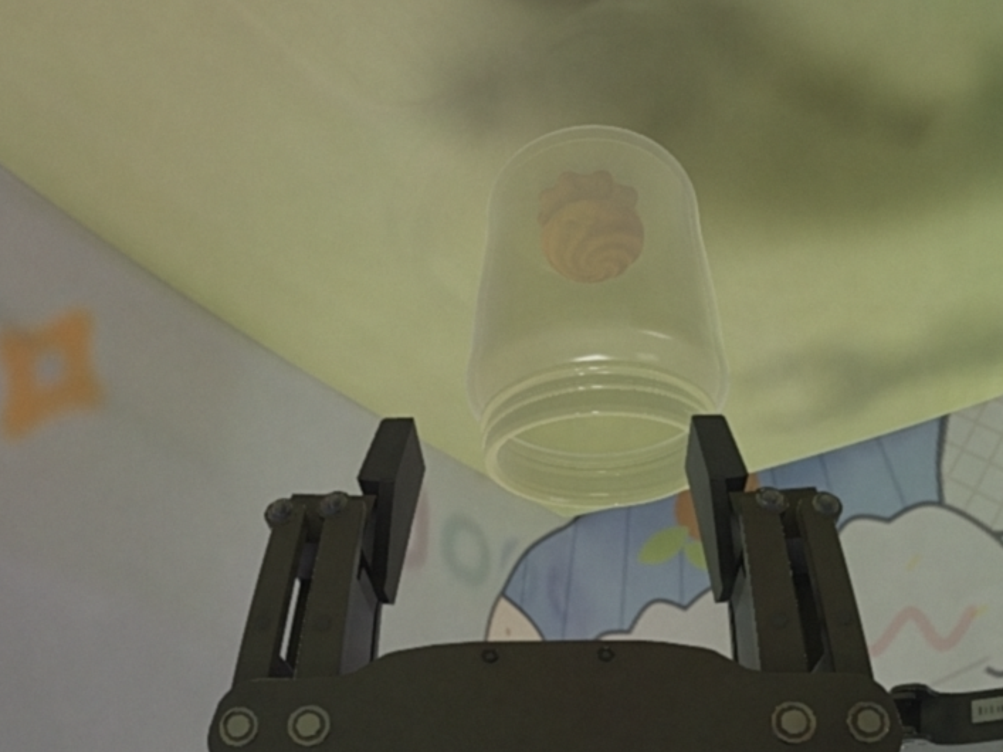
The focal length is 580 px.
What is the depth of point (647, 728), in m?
0.060
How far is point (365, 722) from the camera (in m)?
0.061
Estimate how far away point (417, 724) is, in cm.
6.1
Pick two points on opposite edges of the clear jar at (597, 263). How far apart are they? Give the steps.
Real size ≈ 13.7 cm
Opposite edges: (597, 125), (597, 507)
Size in the image = 507 - 125 = 382 px
